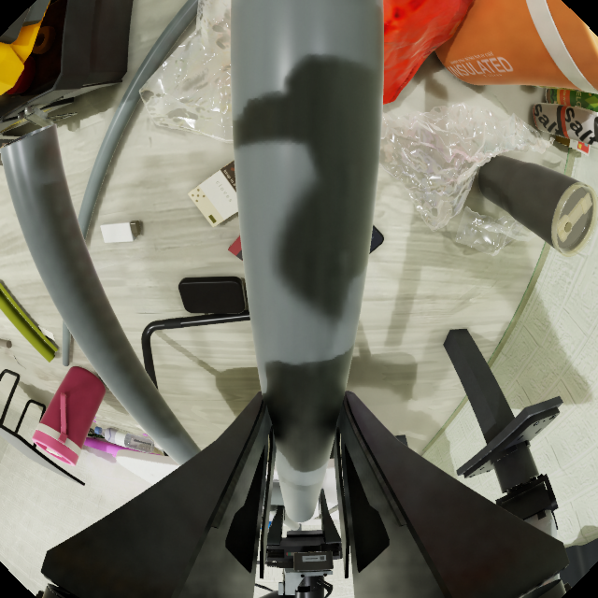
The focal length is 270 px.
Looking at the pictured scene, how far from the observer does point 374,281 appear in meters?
0.413

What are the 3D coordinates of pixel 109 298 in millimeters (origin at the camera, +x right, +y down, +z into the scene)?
(-355, -1, 430)

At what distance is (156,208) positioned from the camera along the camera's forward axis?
0.337 meters

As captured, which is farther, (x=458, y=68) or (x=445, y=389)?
(x=445, y=389)

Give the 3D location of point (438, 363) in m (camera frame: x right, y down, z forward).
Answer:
(0.308, 0.143, 0.539)

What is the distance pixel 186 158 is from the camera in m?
0.299

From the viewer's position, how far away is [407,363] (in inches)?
21.02

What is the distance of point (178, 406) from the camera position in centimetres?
64.2

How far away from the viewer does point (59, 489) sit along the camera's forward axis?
705 millimetres

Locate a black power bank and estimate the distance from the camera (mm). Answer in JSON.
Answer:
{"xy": [216, 302], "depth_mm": 415}

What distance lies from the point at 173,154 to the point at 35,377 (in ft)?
3.215

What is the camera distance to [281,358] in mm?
58

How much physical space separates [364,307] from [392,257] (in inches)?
3.92

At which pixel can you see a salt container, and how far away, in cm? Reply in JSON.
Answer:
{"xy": [552, 123], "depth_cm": 20.0}

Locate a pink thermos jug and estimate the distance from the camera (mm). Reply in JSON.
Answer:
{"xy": [66, 405], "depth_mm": 465}

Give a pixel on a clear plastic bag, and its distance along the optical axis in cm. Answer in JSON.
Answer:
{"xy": [436, 138], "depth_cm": 22.9}

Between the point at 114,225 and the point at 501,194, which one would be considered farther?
the point at 114,225

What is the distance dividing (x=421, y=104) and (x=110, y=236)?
0.473m

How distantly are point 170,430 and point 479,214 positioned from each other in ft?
1.512

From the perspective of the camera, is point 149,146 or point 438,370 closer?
point 149,146

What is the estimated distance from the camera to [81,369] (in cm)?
55.4
